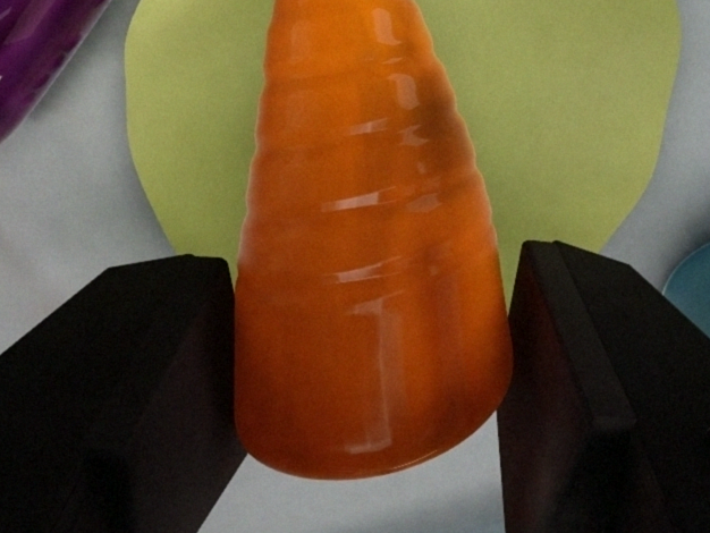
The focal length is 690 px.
Query: Which is at less depth: the spot at pixel <130, 488> or the spot at pixel <558, 248>?
Result: The spot at pixel <130, 488>.
Query: Based on this photo, what's the distance between the orange carrot seen at <403, 367> and the spot at pixel <230, 108>?
Result: 61 mm.
Query: The spot at pixel <230, 108> or the spot at pixel <263, 235>: which one is nearer the camera?
Result: The spot at pixel <263, 235>.
Query: i need the depth for the orange carrot seen at <403, 367>
Result: 62 mm.
Query: Please tell me the depth of the spot at pixel <259, 385> as seen from the camera.
Result: 67 mm.
Query: Estimate depth: the spot at pixel <356, 217>.
Result: 60 mm.
Query: Guess how far the spot at pixel <551, 383> is from the lens.
Result: 62 mm.
